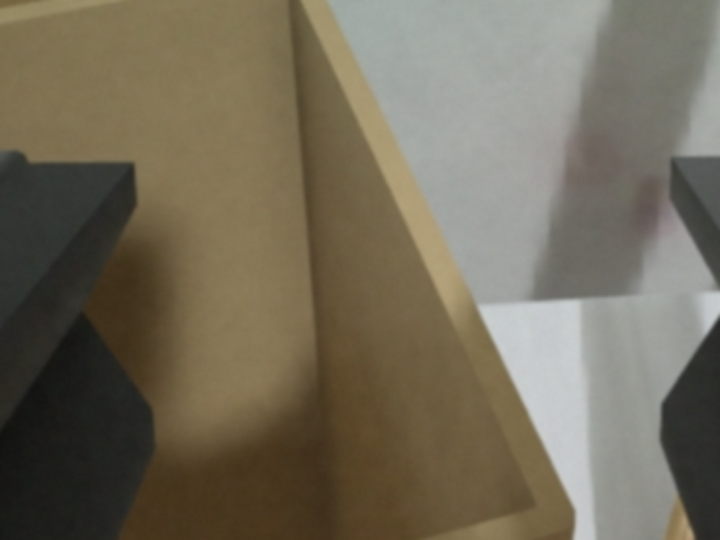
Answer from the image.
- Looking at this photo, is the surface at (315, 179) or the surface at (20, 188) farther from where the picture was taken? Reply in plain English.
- The surface at (315, 179) is deeper.
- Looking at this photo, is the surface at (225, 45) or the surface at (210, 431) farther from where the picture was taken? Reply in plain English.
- The surface at (210, 431) is deeper.
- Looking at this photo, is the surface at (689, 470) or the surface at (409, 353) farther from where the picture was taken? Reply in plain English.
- The surface at (409, 353) is deeper.
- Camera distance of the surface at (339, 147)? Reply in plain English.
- 7.3 inches or so.
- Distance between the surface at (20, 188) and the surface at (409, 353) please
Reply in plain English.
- About 3.2 inches apart.
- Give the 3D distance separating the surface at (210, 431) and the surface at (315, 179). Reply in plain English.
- My estimate is 2.5 inches.
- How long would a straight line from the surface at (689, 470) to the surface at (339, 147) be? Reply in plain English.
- About 3.7 inches, straight-line.
